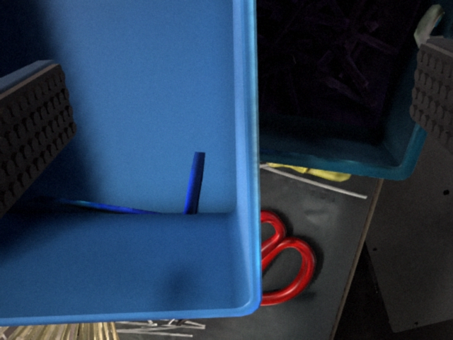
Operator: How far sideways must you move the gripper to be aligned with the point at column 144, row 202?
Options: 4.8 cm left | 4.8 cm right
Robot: 4.8 cm left
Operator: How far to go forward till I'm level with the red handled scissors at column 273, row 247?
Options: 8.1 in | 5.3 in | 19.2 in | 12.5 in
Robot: 8.1 in
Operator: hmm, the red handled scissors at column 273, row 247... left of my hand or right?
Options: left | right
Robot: right
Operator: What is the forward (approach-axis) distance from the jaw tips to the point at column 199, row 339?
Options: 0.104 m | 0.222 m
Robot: 0.222 m
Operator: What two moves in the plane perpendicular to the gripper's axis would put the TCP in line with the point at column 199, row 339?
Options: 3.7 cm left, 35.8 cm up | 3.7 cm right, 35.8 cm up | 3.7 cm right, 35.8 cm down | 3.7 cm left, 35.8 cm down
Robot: 3.7 cm left, 35.8 cm down
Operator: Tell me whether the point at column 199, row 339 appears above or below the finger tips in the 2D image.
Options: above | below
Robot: below
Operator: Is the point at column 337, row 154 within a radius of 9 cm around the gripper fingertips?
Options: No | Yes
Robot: No
